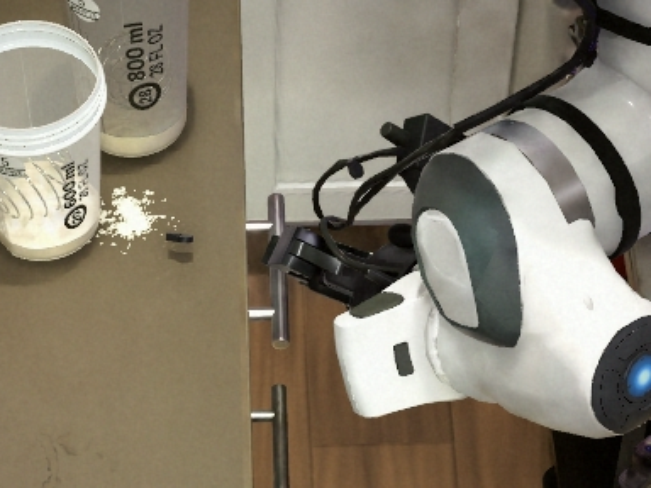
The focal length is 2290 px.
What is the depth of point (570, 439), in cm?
229.3
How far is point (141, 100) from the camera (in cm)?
142.0
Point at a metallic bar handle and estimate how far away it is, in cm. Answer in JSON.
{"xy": [272, 314], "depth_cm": 153.5}
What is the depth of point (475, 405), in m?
2.465
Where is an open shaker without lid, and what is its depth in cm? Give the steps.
Location: (43, 143)
Opposite edges: (27, 20), (27, 259)
Size in pixels = 259 - 20 = 239 px
Actual size: about 14.9 cm
Depth = focal length * actual size / size in pixels = 2290 * 14.9 / 239 = 142.8 cm
